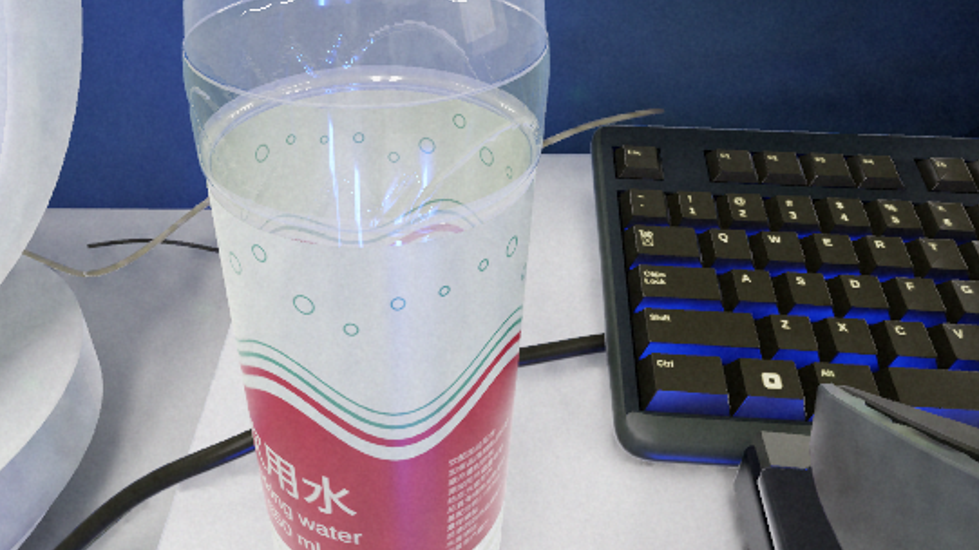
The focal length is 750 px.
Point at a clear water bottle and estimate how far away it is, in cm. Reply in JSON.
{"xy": [319, 185], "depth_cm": 11.5}
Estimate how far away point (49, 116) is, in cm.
25.5
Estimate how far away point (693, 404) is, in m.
0.244
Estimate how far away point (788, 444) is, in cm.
21.4
